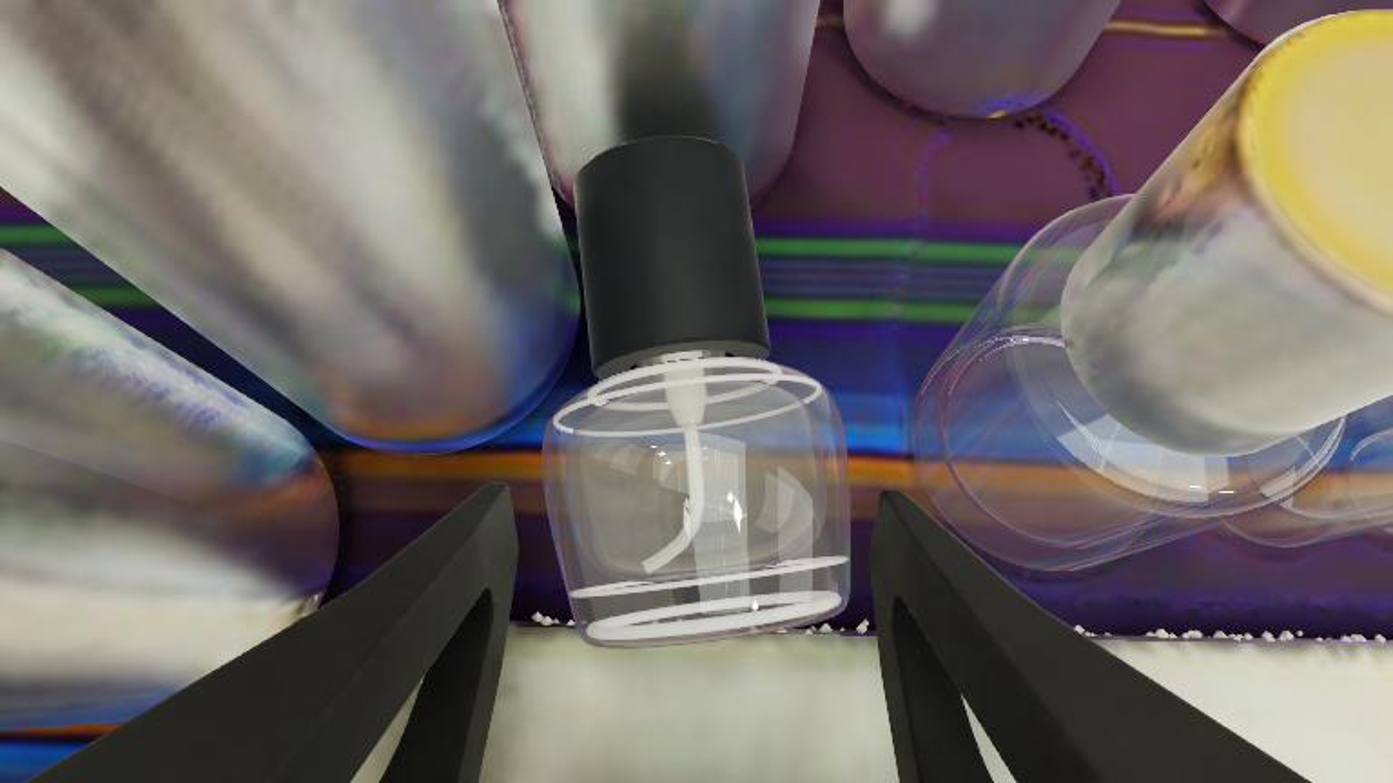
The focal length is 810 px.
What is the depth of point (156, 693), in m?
0.11
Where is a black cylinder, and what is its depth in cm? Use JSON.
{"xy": [662, 276], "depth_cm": 11.3}
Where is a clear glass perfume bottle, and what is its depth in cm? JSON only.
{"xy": [748, 535], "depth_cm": 9.9}
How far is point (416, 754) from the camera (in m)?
0.10
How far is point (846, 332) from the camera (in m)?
0.15
